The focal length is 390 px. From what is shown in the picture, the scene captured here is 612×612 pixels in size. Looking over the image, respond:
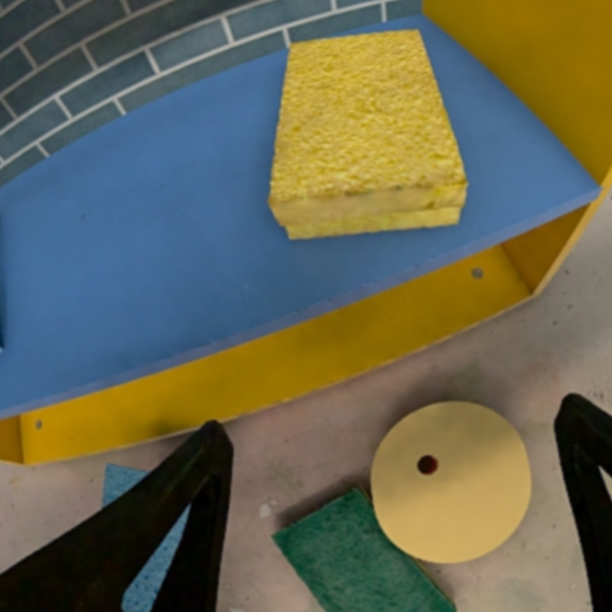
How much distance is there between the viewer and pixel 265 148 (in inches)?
7.82

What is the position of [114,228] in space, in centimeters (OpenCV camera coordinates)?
(-11.0, -4.0, 20.1)

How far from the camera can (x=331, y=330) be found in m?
0.292

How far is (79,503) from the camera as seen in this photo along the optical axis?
292mm

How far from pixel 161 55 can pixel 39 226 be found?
0.254 m

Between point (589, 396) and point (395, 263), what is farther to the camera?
point (589, 396)

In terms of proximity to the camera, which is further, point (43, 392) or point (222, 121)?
point (222, 121)

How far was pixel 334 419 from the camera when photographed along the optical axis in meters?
0.279

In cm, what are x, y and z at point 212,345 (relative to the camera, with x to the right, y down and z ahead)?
(-4.0, 1.7, 16.3)

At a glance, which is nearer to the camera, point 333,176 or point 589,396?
point 333,176

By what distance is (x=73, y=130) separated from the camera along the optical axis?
1.287 ft

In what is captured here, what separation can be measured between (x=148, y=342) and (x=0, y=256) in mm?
166

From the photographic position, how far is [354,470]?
0.261m

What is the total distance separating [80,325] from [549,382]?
30.5 cm

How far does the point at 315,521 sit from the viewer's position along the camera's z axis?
0.770ft

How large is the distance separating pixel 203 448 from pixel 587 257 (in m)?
0.330

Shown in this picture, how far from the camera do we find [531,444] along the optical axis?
236 millimetres
